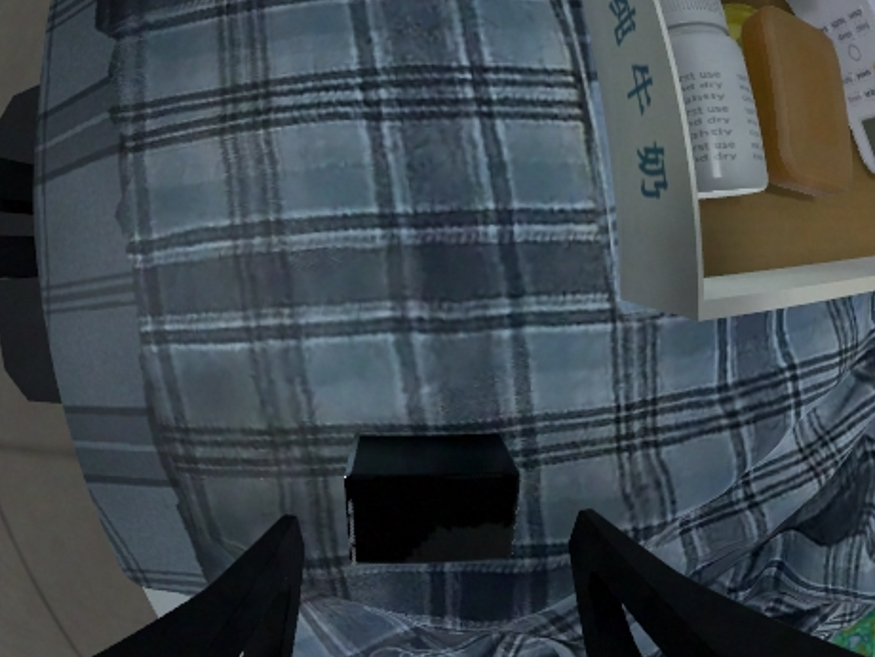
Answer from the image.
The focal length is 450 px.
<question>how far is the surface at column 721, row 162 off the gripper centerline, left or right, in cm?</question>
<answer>right: 7.0 cm</answer>
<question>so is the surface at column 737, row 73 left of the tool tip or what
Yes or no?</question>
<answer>no</answer>
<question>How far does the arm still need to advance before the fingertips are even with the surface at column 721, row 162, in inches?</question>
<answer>1.0 in</answer>
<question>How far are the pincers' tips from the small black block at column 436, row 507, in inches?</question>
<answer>0.4 in</answer>
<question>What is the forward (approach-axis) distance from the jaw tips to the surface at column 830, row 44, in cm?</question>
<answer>4.5 cm</answer>
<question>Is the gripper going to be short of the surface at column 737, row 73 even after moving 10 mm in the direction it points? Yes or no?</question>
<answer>yes</answer>
